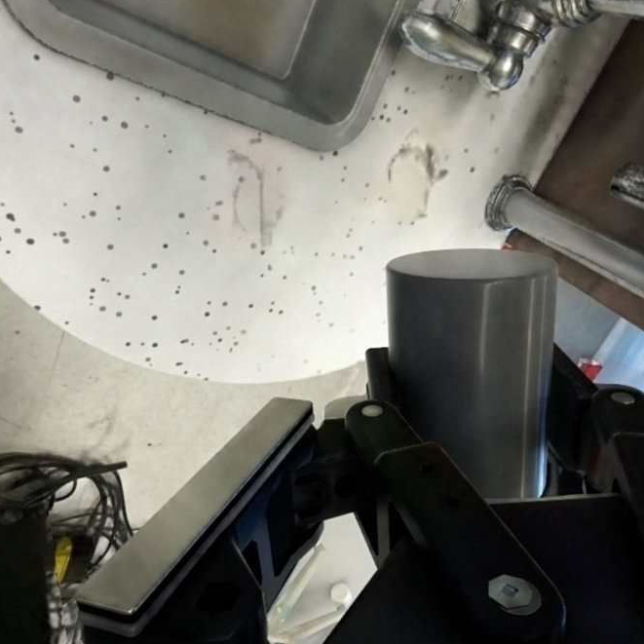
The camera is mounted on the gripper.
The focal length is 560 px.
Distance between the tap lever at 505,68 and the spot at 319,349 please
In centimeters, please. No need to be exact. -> ~22 cm
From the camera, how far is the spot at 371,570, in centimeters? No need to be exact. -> ~191 cm
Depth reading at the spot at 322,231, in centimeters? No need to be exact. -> ~36 cm
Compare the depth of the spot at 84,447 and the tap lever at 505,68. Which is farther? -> The spot at 84,447
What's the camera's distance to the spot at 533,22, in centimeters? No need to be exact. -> ~28 cm
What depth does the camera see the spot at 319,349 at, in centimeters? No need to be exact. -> ~41 cm
